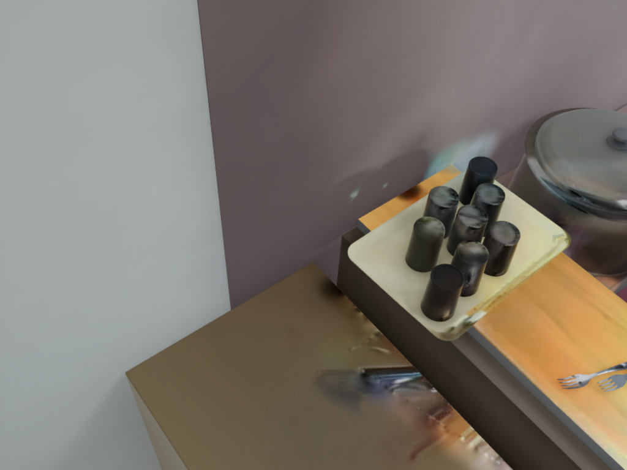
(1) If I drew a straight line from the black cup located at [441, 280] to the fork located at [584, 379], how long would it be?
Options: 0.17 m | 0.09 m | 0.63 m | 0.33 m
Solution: 0.33 m
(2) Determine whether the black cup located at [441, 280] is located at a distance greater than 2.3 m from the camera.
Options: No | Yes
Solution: No
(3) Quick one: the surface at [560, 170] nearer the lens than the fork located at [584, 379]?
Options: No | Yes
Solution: No
